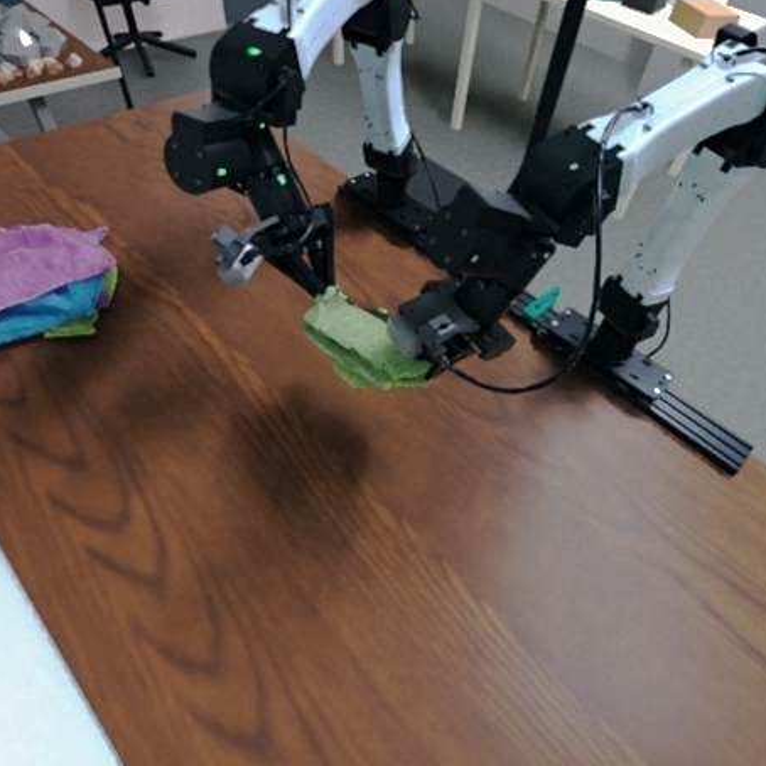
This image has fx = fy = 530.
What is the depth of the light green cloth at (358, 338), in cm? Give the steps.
True size ≈ 14.2 cm
Endpoints: (322, 295), (398, 385)
Size in pixels = √((398 − 322)² + (385 − 295)²) = 118 px
Distance from the camera = focal length × true size / size in pixels = 530 × 14.2 / 118 = 63.8 cm
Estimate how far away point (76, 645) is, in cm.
53.7
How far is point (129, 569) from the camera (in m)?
0.588
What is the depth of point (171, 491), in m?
0.650
